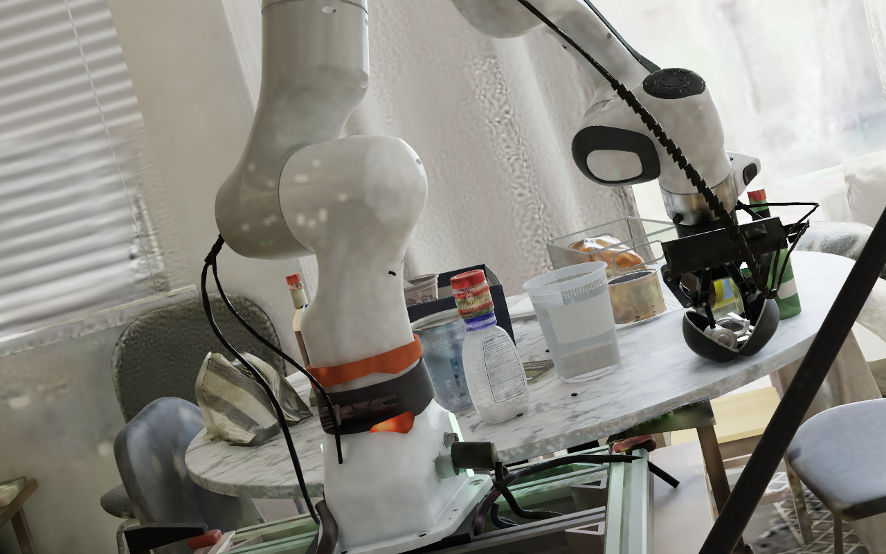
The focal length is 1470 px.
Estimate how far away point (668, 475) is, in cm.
149.5
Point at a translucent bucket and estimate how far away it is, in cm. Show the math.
Position in the image: (558, 301)
Edge pixels: (542, 332), (613, 314)
Span in the image = sqrt((613 - 542)^2 + (332 - 314)^2) = 73 px
Actual span: about 9.6 cm
Depth = focal length * actual span / span in the image = 1470 * 9.6 / 73 = 193.3 cm
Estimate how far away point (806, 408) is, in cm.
115.3
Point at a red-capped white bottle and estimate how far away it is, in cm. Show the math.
Position in the image: (494, 350)
Edge pixels: (481, 329), (507, 418)
Span in the image = sqrt((507 - 481)^2 + (418 - 329)^2) = 93 px
Actual span: about 11.7 cm
Depth = focal length * actual span / span in the image = 1470 * 11.7 / 93 = 184.9 cm
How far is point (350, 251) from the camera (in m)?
1.43
